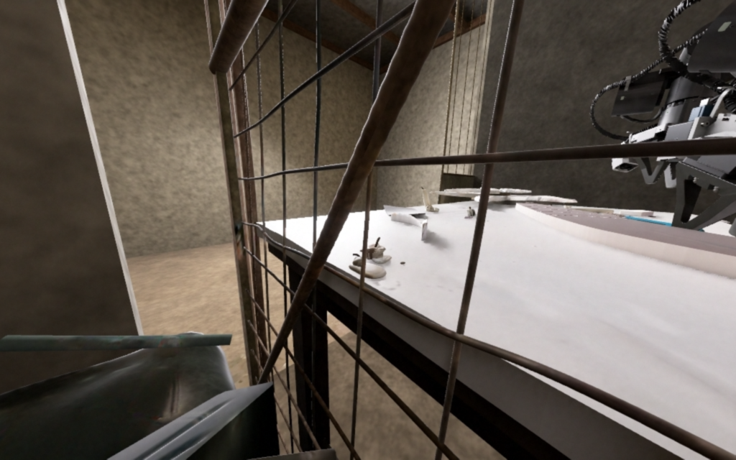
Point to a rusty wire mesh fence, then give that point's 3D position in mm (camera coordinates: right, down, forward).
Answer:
[230, 42], at (-146, -199, 226)

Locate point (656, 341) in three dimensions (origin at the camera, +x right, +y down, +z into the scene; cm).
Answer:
(11.5, 4.4, 8.5)

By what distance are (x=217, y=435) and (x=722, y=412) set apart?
23.3cm

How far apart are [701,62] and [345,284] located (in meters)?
0.406

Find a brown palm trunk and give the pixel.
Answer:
(707,253)

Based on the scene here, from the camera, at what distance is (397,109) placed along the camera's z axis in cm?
8.0

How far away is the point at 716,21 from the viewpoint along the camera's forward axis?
0.644 ft

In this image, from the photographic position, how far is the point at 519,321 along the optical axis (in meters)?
0.095

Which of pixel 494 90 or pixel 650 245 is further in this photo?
pixel 494 90

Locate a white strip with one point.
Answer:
(399,216)

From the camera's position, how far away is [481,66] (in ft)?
4.006

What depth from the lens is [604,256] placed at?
188mm

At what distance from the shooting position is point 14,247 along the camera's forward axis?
30.6 centimetres

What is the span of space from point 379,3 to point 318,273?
0.147 metres

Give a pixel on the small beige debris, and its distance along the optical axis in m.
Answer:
[377, 254], 0.164 m

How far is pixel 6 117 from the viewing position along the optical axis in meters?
0.285

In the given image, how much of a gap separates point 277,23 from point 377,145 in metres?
0.174

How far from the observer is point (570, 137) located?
965 mm

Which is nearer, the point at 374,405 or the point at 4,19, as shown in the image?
the point at 4,19

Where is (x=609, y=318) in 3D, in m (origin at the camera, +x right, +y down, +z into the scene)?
(0.112, 0.041, 0.099)

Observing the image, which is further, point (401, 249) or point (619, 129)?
point (619, 129)
